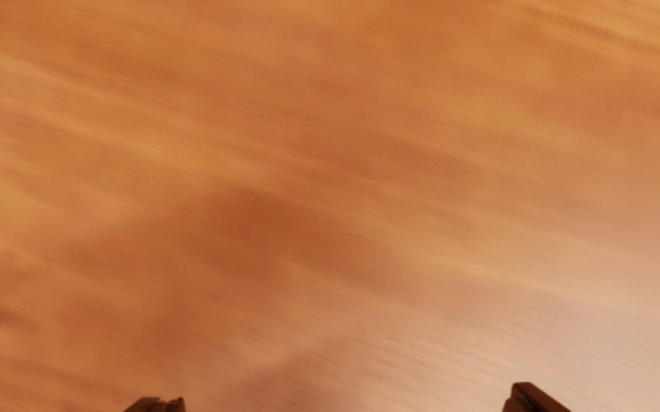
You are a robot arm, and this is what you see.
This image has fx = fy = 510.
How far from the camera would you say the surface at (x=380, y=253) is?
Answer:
about 20.0 cm
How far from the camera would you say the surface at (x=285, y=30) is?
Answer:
about 23.1 cm
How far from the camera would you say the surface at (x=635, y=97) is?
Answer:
about 21.9 cm
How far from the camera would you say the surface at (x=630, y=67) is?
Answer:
about 22.4 cm
